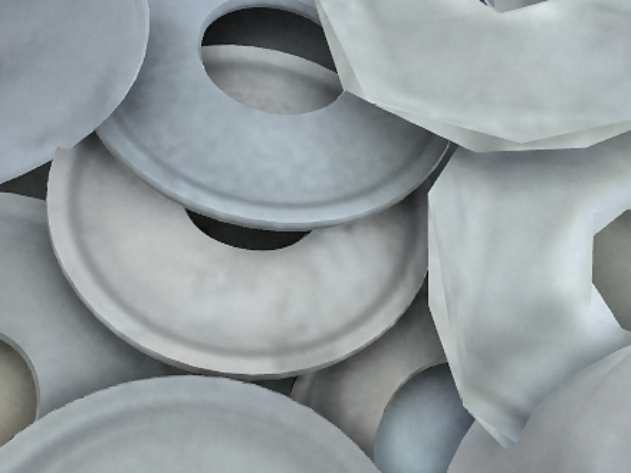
how far apart the spot at (263, 120) and the spot at (532, 341)
Answer in centimeters. Round it.
Answer:
My estimate is 5 centimetres.
how far apart the spot at (611, 117) and the spot at (180, 248)
Answer in centimeters. Round it.
Answer:
My estimate is 5 centimetres.
how far apart the spot at (595, 28) and the spot at (545, 460)
Answer in centimeters. Round it.
Answer:
My estimate is 5 centimetres.
Camera-to-spot at (545, 460) range, in centimeters? Round it.
Answer:
The camera is 7 centimetres from the spot at (545, 460).
Find the distance between the spot at (532, 341) and the camera. Answer in centimeters. Round it.
Answer:
8 centimetres.
distance from camera to the spot at (595, 28), in centimeters? Round it.
Answer:
The spot at (595, 28) sits about 8 centimetres away.
Compute the depth of the spot at (263, 120) in camera coordinates. Answer in centimeters. Round it.
Answer:
Around 10 centimetres.
